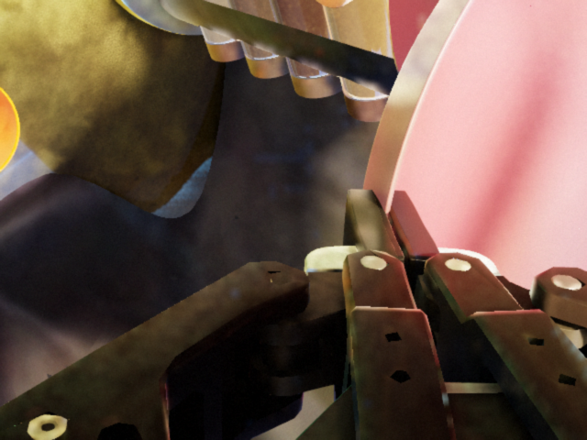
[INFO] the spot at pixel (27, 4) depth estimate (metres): 0.512
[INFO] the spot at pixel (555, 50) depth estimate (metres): 0.203
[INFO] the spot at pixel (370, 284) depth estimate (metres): 0.119
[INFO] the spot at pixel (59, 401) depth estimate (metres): 0.089
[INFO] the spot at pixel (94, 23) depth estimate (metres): 0.547
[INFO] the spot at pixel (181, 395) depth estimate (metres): 0.100
